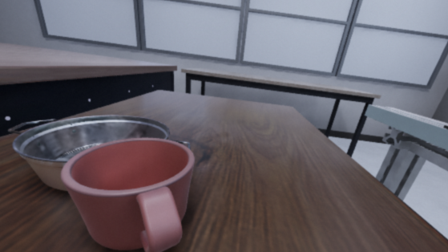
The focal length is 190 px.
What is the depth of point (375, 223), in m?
0.138
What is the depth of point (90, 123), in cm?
18.4
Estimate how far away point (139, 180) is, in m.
0.130
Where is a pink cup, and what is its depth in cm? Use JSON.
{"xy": [142, 176], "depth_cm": 12.9}
